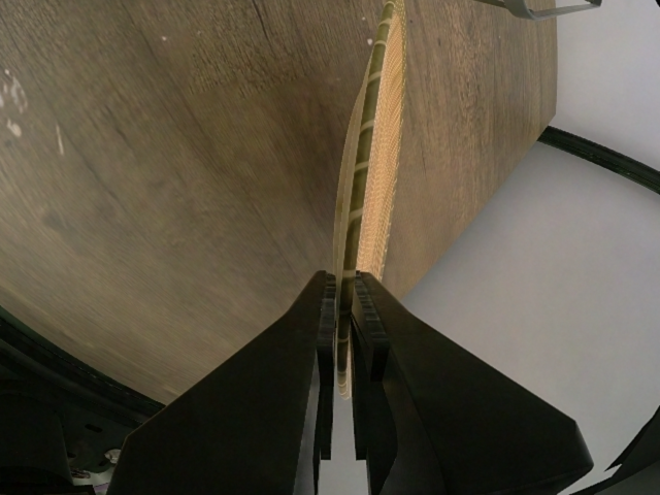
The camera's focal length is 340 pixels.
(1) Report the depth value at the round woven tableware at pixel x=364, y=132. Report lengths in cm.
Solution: The round woven tableware at pixel x=364, y=132 sits about 6.7 centimeters away.
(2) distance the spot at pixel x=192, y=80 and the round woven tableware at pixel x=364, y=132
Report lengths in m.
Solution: It comes to 0.126 meters.
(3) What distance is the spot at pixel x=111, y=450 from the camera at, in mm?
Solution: Its depth is about 194 millimeters.
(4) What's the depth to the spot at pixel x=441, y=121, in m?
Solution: The depth is 0.292 meters.
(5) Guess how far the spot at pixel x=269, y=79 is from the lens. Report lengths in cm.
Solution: Somewhere near 17.4 centimeters.
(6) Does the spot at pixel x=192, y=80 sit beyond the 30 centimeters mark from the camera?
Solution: nope
